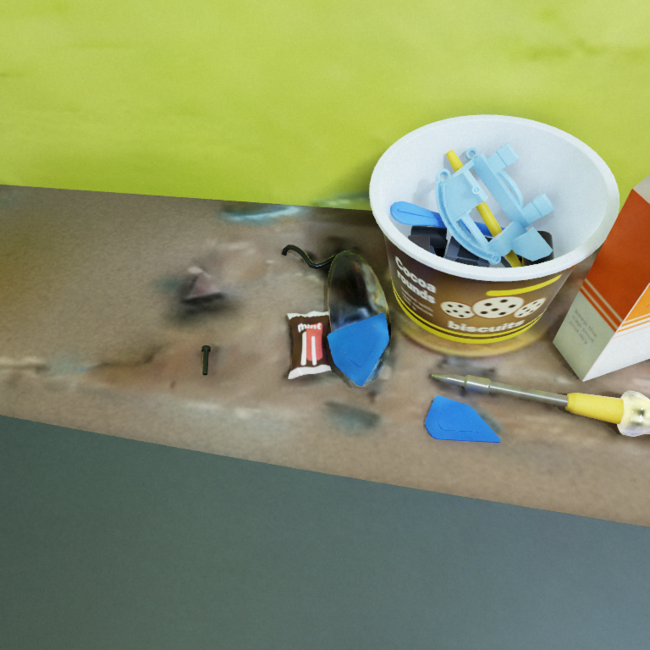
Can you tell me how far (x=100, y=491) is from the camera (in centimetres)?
23.3

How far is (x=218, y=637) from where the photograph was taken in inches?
7.64

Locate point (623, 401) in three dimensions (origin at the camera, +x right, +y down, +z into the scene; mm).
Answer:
(134, 34, 224)

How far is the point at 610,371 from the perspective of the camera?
0.244 meters

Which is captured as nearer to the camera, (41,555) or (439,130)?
(41,555)

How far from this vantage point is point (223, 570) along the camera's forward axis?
0.683ft

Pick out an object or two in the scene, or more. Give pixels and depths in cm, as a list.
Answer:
- pale blue plastic bracket [464,184]: 24.8 cm
- blue pry pick [457,423]: 23.5 cm
- screwdriver [619,411]: 22.2 cm
- small brown wrapper [315,341]: 26.5 cm

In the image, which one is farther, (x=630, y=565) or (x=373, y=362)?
(x=373, y=362)

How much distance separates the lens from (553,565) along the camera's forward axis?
0.197 m

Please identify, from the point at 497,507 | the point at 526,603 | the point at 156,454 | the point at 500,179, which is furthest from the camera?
the point at 500,179

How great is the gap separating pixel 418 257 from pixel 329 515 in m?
0.118

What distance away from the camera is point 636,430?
8.62 inches

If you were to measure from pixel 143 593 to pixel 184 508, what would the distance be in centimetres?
3.6

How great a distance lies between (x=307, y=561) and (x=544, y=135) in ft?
0.764

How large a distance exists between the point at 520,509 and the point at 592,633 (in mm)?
48

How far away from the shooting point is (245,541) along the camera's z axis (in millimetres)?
214

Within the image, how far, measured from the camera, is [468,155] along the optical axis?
0.887 feet

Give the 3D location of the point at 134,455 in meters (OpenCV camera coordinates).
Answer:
(-0.092, 0.064, 0.242)
